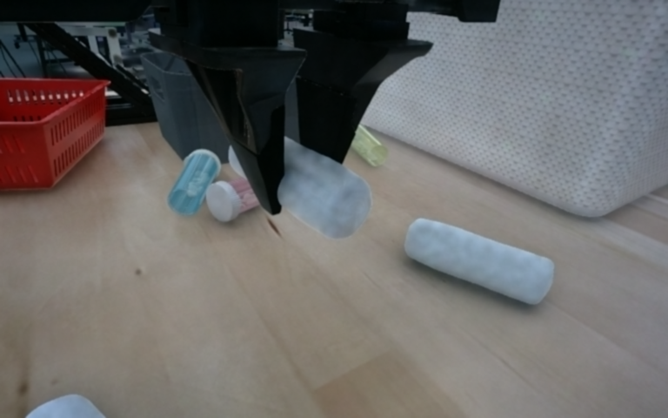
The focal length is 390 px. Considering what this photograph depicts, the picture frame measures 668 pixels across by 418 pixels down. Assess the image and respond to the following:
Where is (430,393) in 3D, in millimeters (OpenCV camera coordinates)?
(40, 76, 159)

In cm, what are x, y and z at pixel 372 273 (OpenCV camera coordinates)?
(2.3, 3.8, 22.8)

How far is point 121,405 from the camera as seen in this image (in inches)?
5.79

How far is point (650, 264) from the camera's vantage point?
0.829ft

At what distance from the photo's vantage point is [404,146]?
0.436 m

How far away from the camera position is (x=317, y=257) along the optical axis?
239 millimetres

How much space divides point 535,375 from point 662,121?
215mm

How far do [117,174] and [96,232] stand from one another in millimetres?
95

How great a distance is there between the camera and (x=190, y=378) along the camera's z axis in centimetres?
15.9

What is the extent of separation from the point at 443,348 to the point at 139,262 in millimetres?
173

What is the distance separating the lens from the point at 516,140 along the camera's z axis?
32.5 centimetres

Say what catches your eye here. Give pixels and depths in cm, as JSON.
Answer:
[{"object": "red basket", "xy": [41, 166], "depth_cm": 28.1}, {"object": "white bandage roll", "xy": [312, 197], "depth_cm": 14.0}, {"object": "small yellow tube", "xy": [366, 144], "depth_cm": 37.3}, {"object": "small teal tube", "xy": [181, 198], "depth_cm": 26.6}]

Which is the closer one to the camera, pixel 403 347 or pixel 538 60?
pixel 403 347

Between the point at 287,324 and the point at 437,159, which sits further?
the point at 437,159

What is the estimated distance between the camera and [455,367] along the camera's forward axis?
0.171m

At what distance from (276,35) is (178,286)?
14.8 cm

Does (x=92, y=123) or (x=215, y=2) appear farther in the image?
(x=92, y=123)

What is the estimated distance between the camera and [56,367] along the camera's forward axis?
160mm
